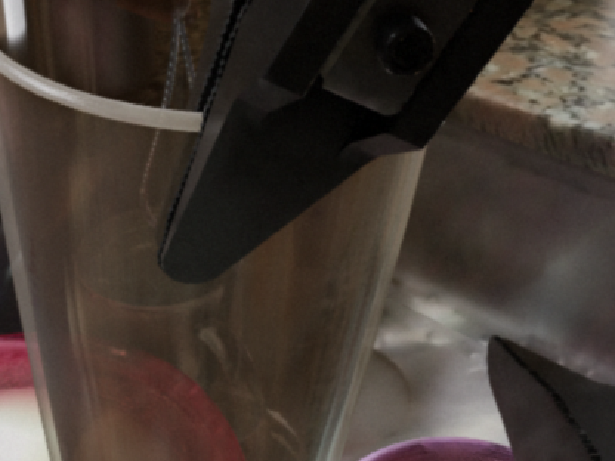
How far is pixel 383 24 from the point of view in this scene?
84 millimetres

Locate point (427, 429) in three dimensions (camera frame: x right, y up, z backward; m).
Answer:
(0.059, -0.097, -0.443)

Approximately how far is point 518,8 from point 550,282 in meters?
0.408

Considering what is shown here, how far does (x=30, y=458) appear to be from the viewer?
0.351m

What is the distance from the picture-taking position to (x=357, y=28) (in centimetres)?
8.4

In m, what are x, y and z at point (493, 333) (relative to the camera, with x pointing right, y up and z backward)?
(0.102, -0.057, -0.499)

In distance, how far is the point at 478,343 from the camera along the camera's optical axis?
0.495 meters

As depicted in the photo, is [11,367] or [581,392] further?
[11,367]

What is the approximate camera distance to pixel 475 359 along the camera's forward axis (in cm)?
48.4

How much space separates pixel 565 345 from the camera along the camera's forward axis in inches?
18.96

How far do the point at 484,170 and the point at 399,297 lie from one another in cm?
9.4

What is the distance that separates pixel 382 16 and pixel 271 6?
0.012 meters

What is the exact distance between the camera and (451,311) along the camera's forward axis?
513 mm

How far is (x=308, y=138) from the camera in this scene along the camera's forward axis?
0.098 metres

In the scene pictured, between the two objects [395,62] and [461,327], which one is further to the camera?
[461,327]

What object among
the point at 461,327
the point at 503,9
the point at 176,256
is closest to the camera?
the point at 503,9

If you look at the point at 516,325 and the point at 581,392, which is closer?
the point at 581,392

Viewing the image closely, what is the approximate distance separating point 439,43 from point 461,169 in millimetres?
405

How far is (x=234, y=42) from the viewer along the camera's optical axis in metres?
0.095

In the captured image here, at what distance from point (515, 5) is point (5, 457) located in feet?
1.046

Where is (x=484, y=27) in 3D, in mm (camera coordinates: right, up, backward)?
(17, 19, -87)

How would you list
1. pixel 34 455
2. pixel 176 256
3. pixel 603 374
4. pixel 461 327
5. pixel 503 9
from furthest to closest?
1. pixel 461 327
2. pixel 603 374
3. pixel 34 455
4. pixel 176 256
5. pixel 503 9

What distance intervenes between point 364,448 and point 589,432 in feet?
1.093
